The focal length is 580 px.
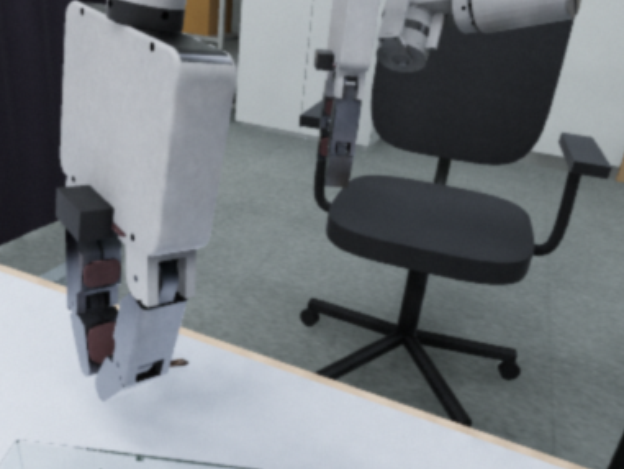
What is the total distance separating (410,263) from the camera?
4.175ft

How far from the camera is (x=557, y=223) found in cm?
139.6

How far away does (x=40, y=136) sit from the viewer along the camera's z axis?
2044mm

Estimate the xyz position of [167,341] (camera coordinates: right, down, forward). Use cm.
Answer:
(-10.4, 7.7, 41.3)

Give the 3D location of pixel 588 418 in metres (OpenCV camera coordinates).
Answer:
(0.719, 0.482, 1.557)

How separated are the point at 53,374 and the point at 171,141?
0.327 m

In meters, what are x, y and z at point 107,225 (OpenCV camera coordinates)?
(-0.138, -0.006, 0.383)

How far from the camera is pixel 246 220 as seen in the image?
246.4 cm

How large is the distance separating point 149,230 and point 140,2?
0.433 feet

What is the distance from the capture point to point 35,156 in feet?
6.748

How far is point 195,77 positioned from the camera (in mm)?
312

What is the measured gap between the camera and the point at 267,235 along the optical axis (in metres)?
2.355

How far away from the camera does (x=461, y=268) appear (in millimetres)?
1247

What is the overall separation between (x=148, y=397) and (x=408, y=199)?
109.9 cm

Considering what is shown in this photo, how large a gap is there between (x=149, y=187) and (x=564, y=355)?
175.3 cm

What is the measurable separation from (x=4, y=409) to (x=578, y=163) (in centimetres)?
110.9

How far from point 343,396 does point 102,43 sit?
373 mm

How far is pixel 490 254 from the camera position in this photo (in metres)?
1.263
